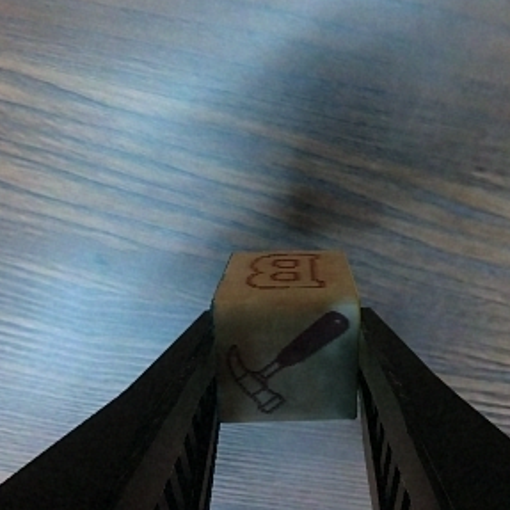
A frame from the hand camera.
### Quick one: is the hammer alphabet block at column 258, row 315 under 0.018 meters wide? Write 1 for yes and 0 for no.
0

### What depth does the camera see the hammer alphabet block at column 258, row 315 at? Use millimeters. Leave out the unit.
81

